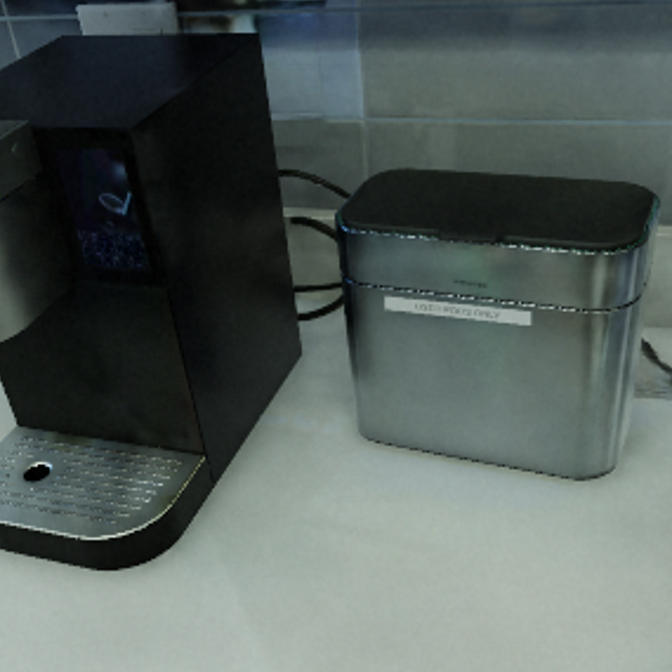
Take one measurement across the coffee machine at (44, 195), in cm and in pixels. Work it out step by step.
True span ≈ 33.0 cm
Edges: (26, 54), (77, 435)
Apparent span = √((77 − 26)² + (435 − 54)²) = 384 px
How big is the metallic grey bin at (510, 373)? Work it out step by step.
True span ≈ 24.0 cm
Edges: (342, 294), (641, 336)
Apparent span = √((641 − 342)² + (336 − 294)²) = 302 px
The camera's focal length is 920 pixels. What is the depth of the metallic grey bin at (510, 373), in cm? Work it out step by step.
Depth = focal length × true span ÷ apparent span = 920 × 24.0 ÷ 302 = 73.1 cm
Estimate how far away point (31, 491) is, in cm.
79.4
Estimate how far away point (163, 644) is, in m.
0.697
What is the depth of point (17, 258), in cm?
66.3
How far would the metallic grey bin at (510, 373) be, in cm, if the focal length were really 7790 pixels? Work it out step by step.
Depth = focal length × true span ÷ apparent span = 7790 × 24.0 ÷ 302 = 619.1 cm
